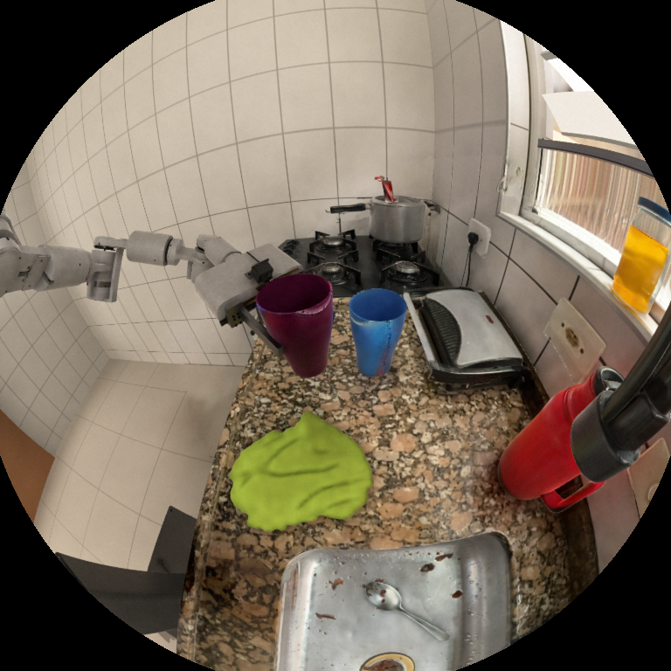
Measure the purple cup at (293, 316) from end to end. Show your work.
Physical size ≈ 13.7 cm
Endpoints: (293, 274), (293, 371)
Apparent size = 371 − 274 = 97 px
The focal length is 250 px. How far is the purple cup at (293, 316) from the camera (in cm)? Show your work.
Distance = focal length × physical size ÷ apparent size = 250 × 13.7 ÷ 97 = 35.3 cm
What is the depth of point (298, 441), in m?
0.326
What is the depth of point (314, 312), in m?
0.262
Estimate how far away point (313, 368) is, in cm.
33.5
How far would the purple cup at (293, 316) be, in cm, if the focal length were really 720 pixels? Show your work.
Distance = focal length × physical size ÷ apparent size = 720 × 13.7 ÷ 97 = 101.7 cm
